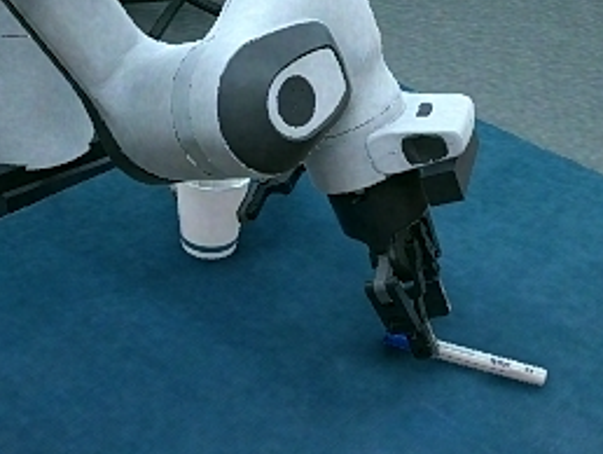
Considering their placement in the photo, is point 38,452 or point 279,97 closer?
point 279,97

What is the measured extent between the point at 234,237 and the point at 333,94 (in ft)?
0.989

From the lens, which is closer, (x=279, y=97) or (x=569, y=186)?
(x=279, y=97)

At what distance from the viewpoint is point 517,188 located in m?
1.022

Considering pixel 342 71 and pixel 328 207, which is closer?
pixel 342 71

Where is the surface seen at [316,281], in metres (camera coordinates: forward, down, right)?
(0.842, 0.053, 0.015)

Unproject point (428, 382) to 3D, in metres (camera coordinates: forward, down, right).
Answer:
(0.744, 0.133, 0.109)

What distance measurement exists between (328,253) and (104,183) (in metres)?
0.258

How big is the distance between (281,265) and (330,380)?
0.160 meters

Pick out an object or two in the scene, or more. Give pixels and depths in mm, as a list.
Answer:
- white marker [515, 370]: 750 mm

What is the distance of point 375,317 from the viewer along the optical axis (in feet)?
2.651

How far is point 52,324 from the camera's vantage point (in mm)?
755

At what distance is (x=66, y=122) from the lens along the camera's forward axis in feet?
3.045

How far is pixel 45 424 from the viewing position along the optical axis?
2.171 ft

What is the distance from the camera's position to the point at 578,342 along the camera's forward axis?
31.81 inches

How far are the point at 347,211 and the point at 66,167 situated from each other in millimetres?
408

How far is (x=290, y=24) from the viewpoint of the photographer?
57.8cm

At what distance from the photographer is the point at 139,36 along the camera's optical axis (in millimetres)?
634
